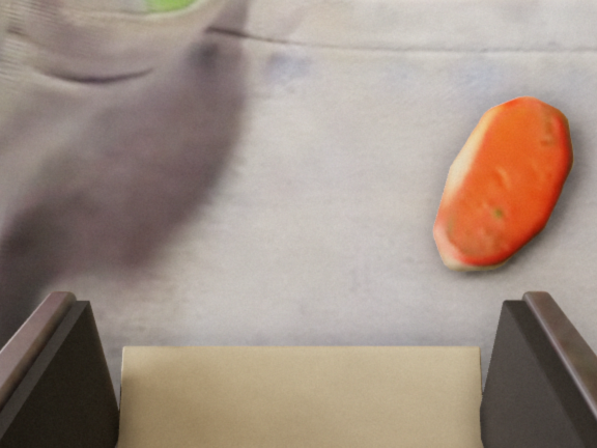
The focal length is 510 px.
**Would the surface at x=312, y=139 be more than 20cm from the camera in this shot?
(A) Yes (B) No**
B

**Depth estimate for the surface at x=253, y=416, please.
(A) 9.0cm (B) 16.5cm (C) 30.2cm**
A

**Say the depth of the surface at x=534, y=232.
(A) 10.8cm (B) 5.9cm (C) 3.2cm**
A

**I'd like the distance from the camera to the surface at x=225, y=359.
(A) 2.0cm (B) 9.1cm (C) 4.3cm (D) 0.9cm**
B

**Find which of the surface at x=215, y=356 and the surface at x=559, y=15 lies farther from the camera.
(A) the surface at x=215, y=356 (B) the surface at x=559, y=15**
B

**The surface at x=392, y=78 is how far from the camera?
(A) 3.4cm (B) 6.5cm (C) 12.5cm (D) 24.1cm**
C

**Say how far the surface at x=215, y=356 is from the surface at x=534, y=232.
(A) 4.2cm (B) 7.1cm (C) 11.8cm**
B

**How far off is the surface at x=253, y=416 from the surface at x=559, y=15?
(A) 16.5cm (B) 7.6cm (C) 11.2cm**
C

